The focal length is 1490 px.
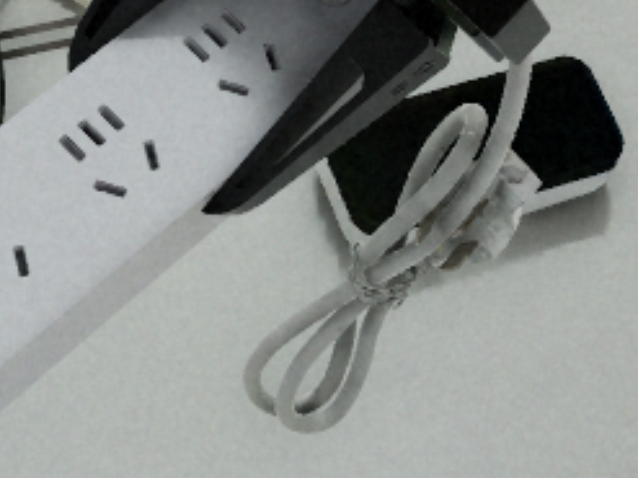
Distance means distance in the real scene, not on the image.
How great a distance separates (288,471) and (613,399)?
14.2cm

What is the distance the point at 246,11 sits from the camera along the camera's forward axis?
0.390 meters

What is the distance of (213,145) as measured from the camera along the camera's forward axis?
37.5 cm

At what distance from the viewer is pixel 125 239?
363mm

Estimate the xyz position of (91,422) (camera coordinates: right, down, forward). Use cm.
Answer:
(-9.0, 7.2, 58.8)

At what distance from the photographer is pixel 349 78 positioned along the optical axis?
377 mm

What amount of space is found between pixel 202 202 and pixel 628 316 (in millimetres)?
315

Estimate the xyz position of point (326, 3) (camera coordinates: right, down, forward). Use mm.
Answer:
(2, -62, 395)

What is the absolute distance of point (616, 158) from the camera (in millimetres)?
634

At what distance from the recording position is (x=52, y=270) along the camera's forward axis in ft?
1.173

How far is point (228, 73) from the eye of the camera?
15.07 inches

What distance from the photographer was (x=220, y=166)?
373 millimetres

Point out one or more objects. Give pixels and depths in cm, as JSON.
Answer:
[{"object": "white power strip", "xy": [16, 249], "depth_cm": 36.0}]
